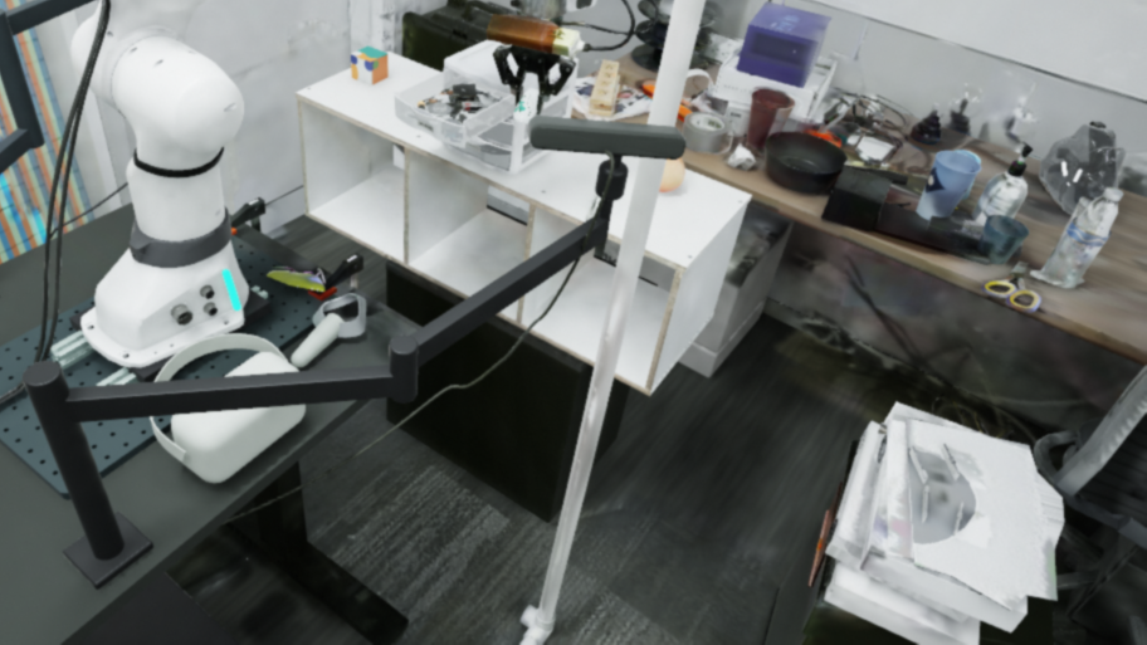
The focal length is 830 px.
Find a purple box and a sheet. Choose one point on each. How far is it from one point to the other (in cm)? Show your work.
Purple box: pixel (764, 53), depth ~ 181.9 cm
Sheet: pixel (1002, 508), depth ~ 124.4 cm
Difference across the image ~ 85.8 cm
Depth difference = 181.9 - 124.4 = 57.5 cm
Distance = sqrt(difference across the image**2 + depth difference**2) = sqrt(85.8**2 + 57.5**2) = 103.3 cm
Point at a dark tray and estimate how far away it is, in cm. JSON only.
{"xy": [966, 230], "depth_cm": 164.5}
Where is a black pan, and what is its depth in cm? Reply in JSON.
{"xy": [794, 155], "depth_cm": 185.4}
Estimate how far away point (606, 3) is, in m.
2.49
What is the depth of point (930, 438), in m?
1.35
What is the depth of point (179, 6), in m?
0.92
